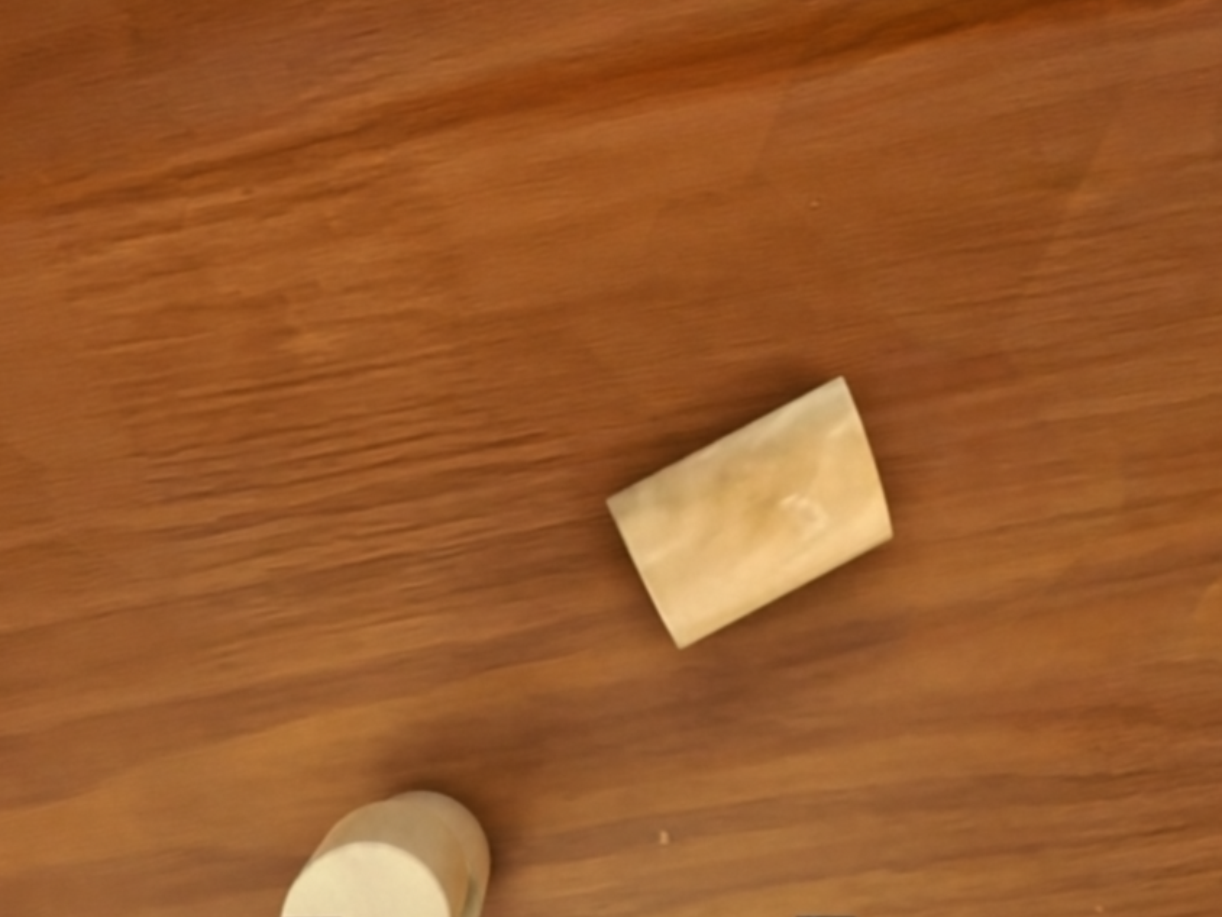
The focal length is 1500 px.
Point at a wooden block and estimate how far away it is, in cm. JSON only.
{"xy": [782, 536], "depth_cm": 28.1}
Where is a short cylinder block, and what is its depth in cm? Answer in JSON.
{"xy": [377, 848], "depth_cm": 25.0}
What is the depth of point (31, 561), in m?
0.32
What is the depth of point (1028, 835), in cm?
30.8
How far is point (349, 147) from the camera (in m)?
0.32
